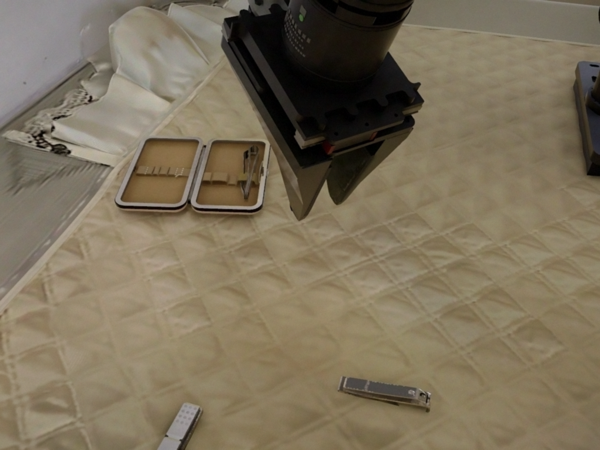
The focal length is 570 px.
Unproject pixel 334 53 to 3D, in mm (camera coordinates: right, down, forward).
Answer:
(17, -84, 279)

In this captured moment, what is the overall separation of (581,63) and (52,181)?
0.576 m

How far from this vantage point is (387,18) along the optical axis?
0.269 meters

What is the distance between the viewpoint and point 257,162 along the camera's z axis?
0.522 metres

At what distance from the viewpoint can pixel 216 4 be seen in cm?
89.1

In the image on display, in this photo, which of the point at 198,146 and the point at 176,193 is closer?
the point at 176,193

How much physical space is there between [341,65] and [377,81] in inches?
1.49

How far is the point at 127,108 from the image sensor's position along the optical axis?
0.619m

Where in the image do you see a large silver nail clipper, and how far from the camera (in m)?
(174, 442), 0.318 m

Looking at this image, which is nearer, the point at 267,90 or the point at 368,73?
the point at 368,73

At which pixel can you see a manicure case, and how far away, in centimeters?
(213,168), 52.1 centimeters

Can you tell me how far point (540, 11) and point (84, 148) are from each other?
735 mm

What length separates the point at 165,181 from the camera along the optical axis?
505mm

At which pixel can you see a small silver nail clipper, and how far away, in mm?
(346, 384), 352 mm

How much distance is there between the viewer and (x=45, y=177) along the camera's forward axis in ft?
1.749

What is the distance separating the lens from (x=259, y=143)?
547mm

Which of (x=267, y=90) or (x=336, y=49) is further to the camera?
(x=267, y=90)

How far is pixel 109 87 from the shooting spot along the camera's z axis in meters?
0.623

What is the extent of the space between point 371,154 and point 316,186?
1.49 inches

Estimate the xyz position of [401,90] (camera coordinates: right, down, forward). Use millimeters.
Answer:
(57, -75, 318)
